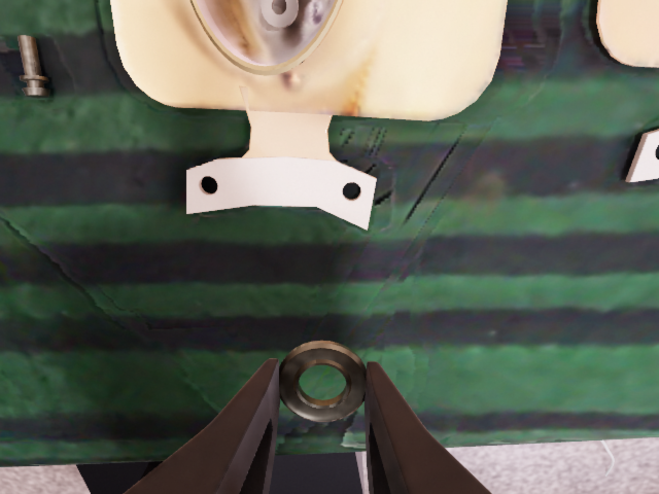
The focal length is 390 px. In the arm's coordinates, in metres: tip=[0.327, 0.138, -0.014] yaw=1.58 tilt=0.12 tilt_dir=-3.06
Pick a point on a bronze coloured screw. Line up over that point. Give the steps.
Bronze coloured screw: pixel (35, 92)
Going straight down, the gripper lands at: (328, 281)
Error right in the picture ≈ -0.104 m
Error up in the picture ≈ 0.074 m
Picture right, in the arm's axes = (cos(yaw), sin(yaw)) = (cos(1.58), sin(1.58)) = (-0.009, 1.000)
Picture up, in the arm's axes = (-sin(yaw), cos(yaw)) = (-1.000, -0.009)
Move = error right · picture right + error up · picture up = -0.104 · (-0.009, 1.000) + 0.074 · (-1.000, -0.009) = (-0.073, -0.105) m
New position = tip + move = (0.327, 0.138) + (-0.073, -0.105) = (0.254, 0.033) m
Length of the move = √((-0.073)² + (-0.105)²) = 0.128 m
Lined up to begin with (within 0.02 m)? 0.128 ≥ 0.02, so no
